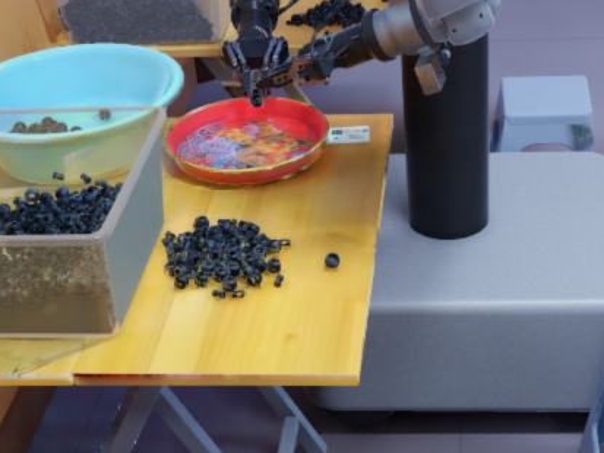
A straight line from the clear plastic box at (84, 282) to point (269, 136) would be 0.49 m long.
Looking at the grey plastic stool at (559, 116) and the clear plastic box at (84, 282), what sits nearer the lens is the clear plastic box.
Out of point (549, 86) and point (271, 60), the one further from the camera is point (549, 86).
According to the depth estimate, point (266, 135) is 1.63 m from the camera.
